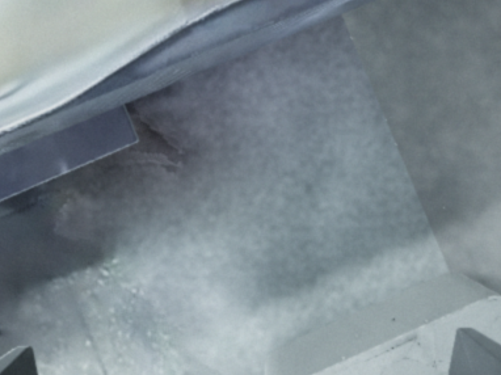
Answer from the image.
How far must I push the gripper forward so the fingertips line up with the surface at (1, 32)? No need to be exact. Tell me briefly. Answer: 27 centimetres ahead.
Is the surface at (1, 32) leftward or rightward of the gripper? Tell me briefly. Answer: Easy: left.
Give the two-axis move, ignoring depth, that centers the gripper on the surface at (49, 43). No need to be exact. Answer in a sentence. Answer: The offset is 13 centimetres to the left and 2 centimetres up.
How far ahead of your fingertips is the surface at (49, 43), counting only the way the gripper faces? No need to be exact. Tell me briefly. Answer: Roughly 26 centimetres.
